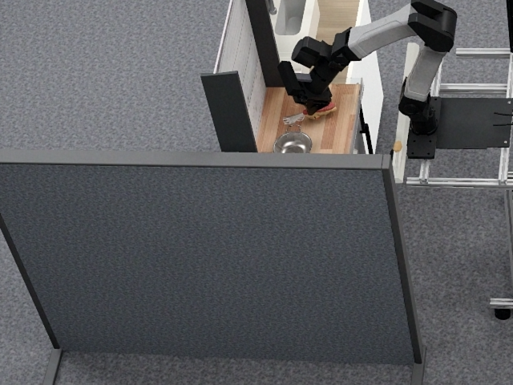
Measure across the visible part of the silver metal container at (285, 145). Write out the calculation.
Physical span ≈ 8.4 cm
Edges: (277, 138), (310, 138)
Span in pixels = 310 - 277 = 33 px
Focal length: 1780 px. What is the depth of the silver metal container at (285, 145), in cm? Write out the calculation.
Depth = focal length * physical span / span in pixels = 1780 * 8.4 / 33 = 453.1 cm
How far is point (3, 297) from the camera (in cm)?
514.5
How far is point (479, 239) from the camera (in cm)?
499.4
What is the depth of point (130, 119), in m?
5.508
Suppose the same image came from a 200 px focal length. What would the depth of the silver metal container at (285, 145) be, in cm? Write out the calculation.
Depth = focal length * physical span / span in pixels = 200 * 8.4 / 33 = 50.9 cm
